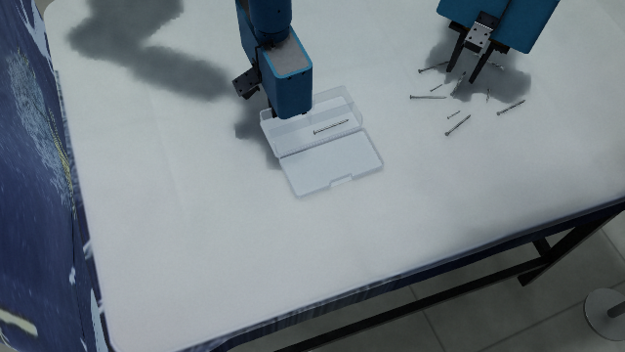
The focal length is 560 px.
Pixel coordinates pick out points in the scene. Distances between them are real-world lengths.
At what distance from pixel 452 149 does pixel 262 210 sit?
0.292 m

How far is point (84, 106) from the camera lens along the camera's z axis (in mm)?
803

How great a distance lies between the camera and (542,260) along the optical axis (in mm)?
1357

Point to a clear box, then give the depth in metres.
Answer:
(325, 164), 0.783 metres

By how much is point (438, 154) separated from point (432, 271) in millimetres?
175

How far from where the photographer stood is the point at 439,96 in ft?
2.809

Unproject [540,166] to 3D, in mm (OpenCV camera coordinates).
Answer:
(330, -13, 810)

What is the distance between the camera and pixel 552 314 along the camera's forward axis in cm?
147.5

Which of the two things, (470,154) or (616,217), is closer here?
(470,154)

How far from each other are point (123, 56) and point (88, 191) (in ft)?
0.764

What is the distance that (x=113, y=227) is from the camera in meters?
0.716

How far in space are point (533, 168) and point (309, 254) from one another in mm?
354

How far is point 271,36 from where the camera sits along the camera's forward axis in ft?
2.107

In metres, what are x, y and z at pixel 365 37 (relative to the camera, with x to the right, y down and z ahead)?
(0.086, -0.224, 0.908)

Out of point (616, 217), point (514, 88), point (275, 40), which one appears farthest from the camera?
point (616, 217)

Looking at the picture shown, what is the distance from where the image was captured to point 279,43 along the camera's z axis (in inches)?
25.71

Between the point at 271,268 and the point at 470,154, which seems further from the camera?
the point at 470,154

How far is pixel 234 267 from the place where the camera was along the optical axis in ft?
2.301
